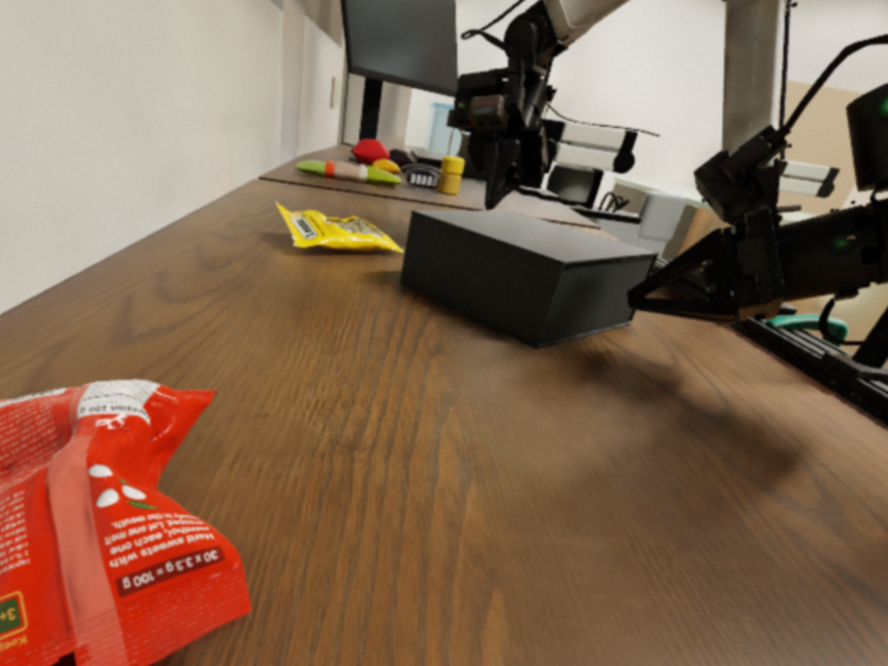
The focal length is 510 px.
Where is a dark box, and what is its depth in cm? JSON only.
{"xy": [518, 288], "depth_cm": 48.3}
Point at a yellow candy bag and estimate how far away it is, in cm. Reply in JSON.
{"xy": [349, 230], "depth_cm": 68.9}
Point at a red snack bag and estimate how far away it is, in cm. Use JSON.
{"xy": [58, 494], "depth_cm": 17.4}
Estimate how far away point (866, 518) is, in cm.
31.4
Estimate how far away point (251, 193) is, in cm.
100.2
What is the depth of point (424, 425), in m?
0.337
